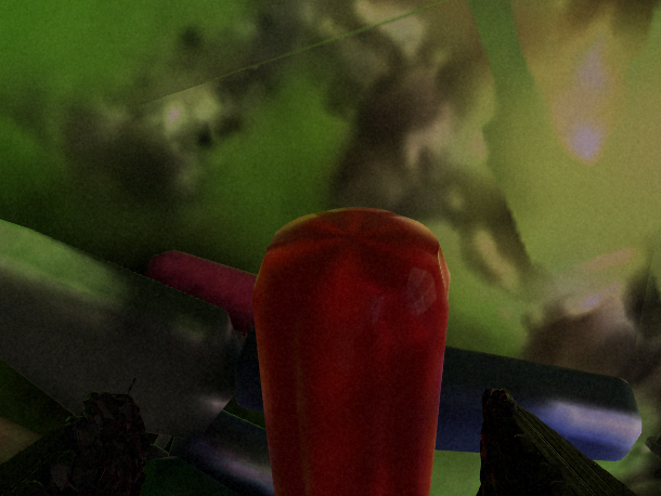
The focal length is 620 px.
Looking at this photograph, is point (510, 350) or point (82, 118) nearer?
point (82, 118)

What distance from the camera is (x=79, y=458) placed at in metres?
0.08

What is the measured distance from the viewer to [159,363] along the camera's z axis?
0.14 meters

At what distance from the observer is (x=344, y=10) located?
0.13m

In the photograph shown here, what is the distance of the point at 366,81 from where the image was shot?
138mm

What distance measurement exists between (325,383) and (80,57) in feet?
0.31

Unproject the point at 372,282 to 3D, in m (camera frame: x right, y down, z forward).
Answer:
(0.006, 0.005, 0.086)

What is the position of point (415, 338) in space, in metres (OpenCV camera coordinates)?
(0.012, 0.013, 0.088)

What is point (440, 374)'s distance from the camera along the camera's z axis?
0.10 meters

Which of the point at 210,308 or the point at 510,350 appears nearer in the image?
the point at 210,308

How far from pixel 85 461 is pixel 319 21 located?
0.10 m

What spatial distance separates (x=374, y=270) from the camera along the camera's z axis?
0.09m

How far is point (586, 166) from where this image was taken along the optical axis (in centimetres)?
14.5

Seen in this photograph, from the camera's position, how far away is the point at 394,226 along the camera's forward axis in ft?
0.32

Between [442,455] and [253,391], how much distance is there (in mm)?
73

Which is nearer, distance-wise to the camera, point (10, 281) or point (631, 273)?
point (10, 281)

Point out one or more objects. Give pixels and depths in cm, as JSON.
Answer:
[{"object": "red handled screwdriver", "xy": [364, 342], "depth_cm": 8.5}]

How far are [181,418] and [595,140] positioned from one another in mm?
118
